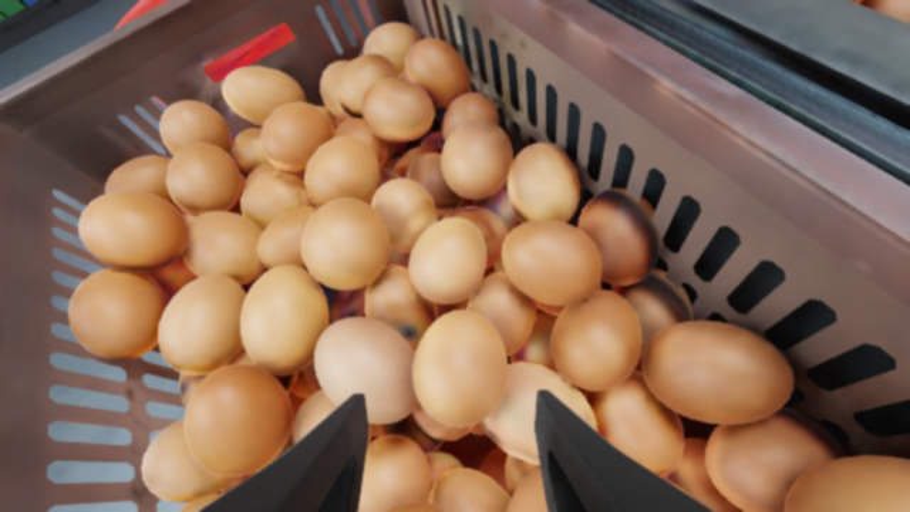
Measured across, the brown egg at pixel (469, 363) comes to 0.04 meters.
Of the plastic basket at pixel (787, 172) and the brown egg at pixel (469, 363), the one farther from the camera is the brown egg.
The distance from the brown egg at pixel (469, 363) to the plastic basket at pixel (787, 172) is 0.12 meters.
